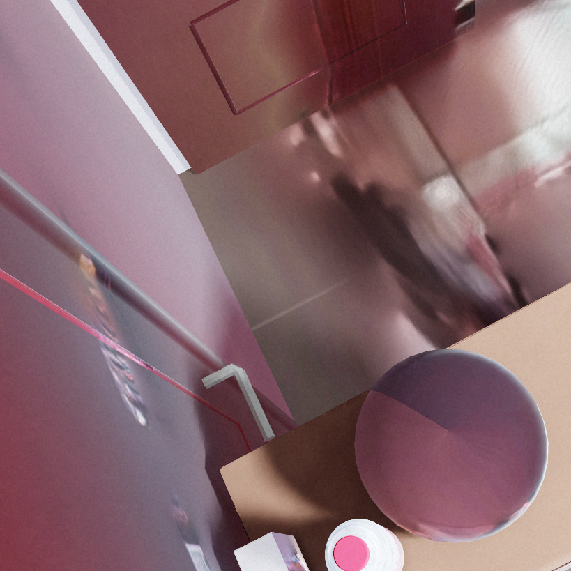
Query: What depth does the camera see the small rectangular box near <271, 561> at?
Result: 79.6 cm
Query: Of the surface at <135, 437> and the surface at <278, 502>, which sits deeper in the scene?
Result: the surface at <278, 502>
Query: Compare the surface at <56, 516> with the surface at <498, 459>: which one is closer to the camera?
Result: the surface at <56, 516>
